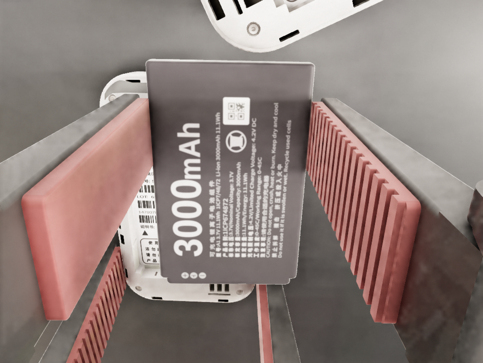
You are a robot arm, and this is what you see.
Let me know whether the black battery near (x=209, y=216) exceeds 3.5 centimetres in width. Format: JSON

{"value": true}

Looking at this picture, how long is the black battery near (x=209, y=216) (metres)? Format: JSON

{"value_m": 0.076}

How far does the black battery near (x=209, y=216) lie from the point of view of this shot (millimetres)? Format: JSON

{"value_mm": 131}

